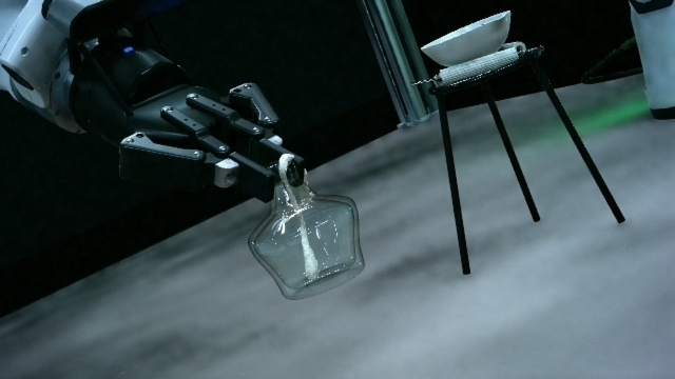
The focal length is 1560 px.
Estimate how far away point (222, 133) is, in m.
1.106
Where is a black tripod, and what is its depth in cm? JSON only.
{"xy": [508, 66], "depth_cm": 104.3}
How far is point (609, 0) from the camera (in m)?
1.729
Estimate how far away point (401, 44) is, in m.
1.996
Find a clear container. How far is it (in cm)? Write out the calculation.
Location: (308, 240)
Endpoints: (274, 188), (344, 282)
Span in the image = sqrt((344 - 274)**2 + (282 - 188)**2) = 117 px
True span ~ 7.9 cm
Depth = focal length * true span / span in the image = 1560 * 7.9 / 117 = 105.3 cm
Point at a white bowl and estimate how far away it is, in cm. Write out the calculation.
Location: (439, 51)
Endpoints: (430, 57), (509, 28)
Span in the image = sqrt((509 - 430)**2 + (57 - 28)**2) = 84 px
True span ~ 5.7 cm
Depth = focal length * true span / span in the image = 1560 * 5.7 / 84 = 105.9 cm
